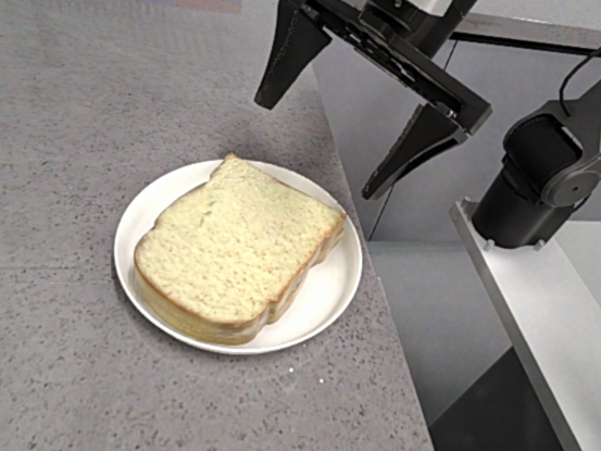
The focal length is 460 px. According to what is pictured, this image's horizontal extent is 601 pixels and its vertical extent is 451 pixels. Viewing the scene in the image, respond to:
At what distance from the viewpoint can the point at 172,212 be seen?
0.325m

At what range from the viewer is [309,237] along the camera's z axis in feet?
1.093

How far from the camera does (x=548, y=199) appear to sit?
18.56 inches

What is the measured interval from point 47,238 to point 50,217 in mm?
20

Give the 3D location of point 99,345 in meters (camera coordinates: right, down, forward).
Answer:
(-0.126, 0.074, 0.296)

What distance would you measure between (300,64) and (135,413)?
0.833 feet

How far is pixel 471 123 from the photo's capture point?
265 mm

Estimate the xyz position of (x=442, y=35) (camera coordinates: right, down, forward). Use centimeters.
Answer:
(8.9, -11.8, 27.6)

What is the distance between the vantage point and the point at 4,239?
0.334 metres

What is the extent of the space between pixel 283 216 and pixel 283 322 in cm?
7.6

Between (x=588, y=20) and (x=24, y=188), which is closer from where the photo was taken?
(x=24, y=188)

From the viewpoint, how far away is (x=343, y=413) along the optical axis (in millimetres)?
294

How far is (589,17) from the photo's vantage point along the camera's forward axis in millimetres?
944

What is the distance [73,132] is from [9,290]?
17.1 cm

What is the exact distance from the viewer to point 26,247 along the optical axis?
1.092ft

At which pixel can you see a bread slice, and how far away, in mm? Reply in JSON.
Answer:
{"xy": [268, 240], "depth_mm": 324}

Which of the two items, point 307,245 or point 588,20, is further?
point 588,20

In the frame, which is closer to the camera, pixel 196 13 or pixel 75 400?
pixel 75 400

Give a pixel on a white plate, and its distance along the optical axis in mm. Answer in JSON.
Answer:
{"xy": [333, 288], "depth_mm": 350}
